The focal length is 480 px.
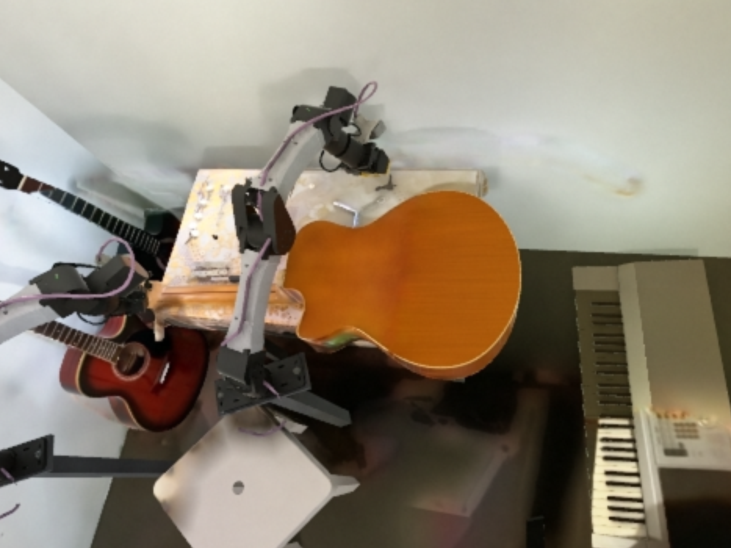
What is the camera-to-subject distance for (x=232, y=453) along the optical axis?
1.238m

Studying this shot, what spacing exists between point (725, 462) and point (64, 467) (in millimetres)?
1728

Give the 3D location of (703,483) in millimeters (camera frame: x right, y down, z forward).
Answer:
(908, 561, 1253)

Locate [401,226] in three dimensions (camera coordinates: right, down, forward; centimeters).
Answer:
(7.3, -9.7, 96.6)

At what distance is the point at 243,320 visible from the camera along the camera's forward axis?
88.2 cm

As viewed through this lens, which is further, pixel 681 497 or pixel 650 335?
pixel 650 335

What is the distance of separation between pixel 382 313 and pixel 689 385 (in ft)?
3.405

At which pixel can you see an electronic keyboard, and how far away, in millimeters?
[634, 412], 1389 millimeters

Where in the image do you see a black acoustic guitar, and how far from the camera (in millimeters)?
(160, 227), 1639 millimeters

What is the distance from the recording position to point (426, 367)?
844mm

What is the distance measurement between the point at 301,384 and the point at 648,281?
116.7 centimetres

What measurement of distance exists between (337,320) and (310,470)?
477mm

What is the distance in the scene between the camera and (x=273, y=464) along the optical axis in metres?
1.203

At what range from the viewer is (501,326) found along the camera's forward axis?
839mm

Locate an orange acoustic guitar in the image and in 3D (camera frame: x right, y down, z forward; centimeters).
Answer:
(448,263), at (15.9, -2.0, 90.9)

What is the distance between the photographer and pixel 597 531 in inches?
51.61

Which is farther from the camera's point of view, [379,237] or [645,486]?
[645,486]

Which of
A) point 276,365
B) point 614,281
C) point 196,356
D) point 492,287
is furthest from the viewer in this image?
point 196,356

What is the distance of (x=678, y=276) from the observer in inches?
57.91

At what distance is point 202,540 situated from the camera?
117.0cm
